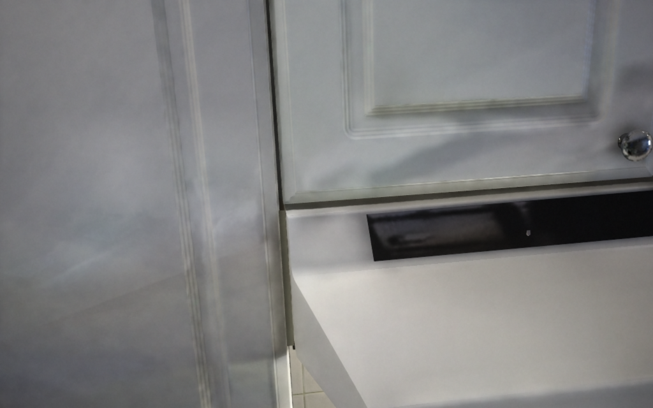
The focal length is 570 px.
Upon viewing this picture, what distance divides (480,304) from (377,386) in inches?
5.23

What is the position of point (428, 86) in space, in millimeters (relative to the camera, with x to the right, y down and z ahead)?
(94, -108, 523)

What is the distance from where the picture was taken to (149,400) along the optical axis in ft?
1.905

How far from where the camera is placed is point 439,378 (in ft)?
1.494

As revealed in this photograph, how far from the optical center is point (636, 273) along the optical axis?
551mm

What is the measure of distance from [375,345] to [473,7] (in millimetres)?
308

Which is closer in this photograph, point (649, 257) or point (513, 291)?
point (513, 291)

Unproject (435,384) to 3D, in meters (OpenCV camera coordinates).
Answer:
(0.086, 0.142, 0.451)

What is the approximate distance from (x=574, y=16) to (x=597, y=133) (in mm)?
115

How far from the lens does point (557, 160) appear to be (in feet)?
1.836

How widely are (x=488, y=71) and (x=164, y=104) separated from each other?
293mm

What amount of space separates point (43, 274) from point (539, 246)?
1.566 ft

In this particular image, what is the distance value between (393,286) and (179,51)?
0.935 ft

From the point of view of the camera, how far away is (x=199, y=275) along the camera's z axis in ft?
1.806

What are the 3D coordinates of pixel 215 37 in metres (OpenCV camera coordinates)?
(-0.094, -0.141, 0.483)

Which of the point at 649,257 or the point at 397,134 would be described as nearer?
the point at 397,134

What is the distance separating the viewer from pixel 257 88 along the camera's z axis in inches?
19.76

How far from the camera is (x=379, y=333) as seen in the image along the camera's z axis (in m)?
0.492

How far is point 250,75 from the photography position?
0.496 meters

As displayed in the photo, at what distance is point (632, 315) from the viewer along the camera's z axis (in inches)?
20.01

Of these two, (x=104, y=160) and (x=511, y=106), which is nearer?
(x=104, y=160)
